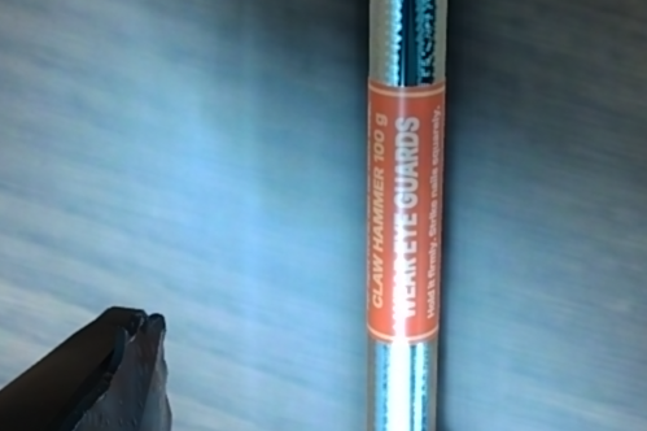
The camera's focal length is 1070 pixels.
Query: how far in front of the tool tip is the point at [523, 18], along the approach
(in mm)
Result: about 56 mm
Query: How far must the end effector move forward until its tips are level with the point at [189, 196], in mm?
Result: about 49 mm
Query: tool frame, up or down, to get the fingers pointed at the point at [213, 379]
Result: down
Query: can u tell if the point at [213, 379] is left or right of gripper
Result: left
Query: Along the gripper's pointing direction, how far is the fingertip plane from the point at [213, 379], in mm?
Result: about 42 mm
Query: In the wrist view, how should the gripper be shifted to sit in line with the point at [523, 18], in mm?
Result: right by 11 mm and up by 10 mm
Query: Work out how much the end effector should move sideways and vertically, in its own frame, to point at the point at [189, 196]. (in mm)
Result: left by 34 mm and down by 15 mm
